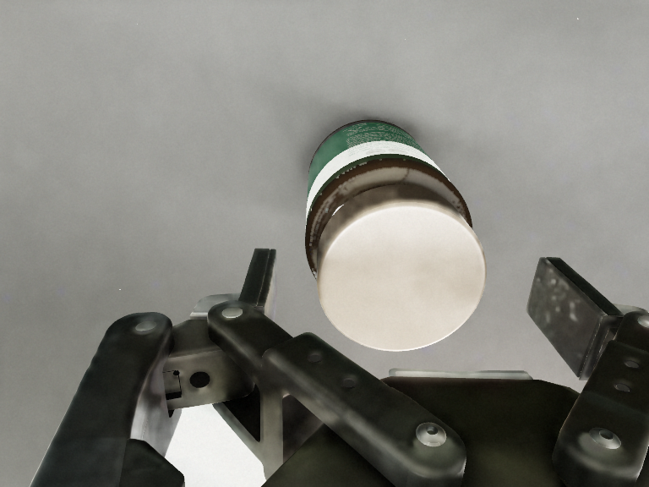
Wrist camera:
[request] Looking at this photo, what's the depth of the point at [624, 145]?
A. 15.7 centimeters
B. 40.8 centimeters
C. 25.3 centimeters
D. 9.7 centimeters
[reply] C
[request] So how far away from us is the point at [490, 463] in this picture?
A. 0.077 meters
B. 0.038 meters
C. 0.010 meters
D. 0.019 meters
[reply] A
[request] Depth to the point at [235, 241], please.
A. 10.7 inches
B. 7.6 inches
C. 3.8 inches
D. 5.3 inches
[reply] A
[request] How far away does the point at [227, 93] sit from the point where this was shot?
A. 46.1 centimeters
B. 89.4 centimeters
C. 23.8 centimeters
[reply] C
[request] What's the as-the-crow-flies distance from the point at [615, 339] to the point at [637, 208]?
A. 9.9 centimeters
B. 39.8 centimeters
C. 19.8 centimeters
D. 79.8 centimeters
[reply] C
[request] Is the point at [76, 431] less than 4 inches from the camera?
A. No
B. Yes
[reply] B
